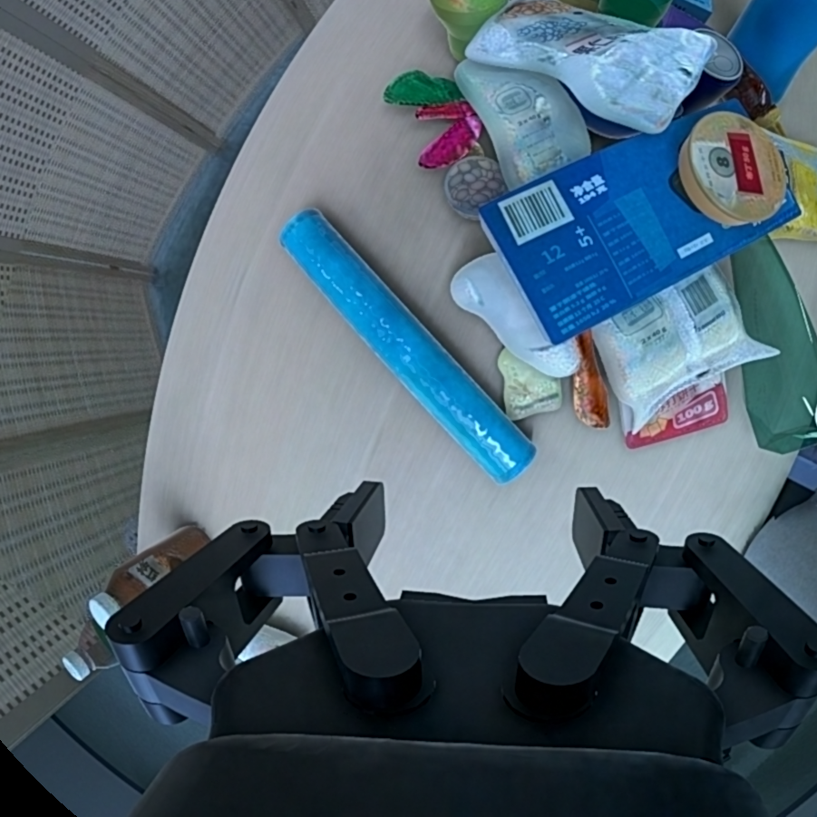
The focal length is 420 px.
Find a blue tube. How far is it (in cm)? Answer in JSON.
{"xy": [306, 242], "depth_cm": 32.5}
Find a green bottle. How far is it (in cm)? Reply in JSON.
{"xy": [468, 8], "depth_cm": 24.9}
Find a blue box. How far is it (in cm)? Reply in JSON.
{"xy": [598, 262], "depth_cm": 25.1}
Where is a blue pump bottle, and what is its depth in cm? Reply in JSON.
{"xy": [760, 34], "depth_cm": 25.5}
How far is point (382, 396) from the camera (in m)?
0.37
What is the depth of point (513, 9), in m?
0.26
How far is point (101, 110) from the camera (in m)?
0.63
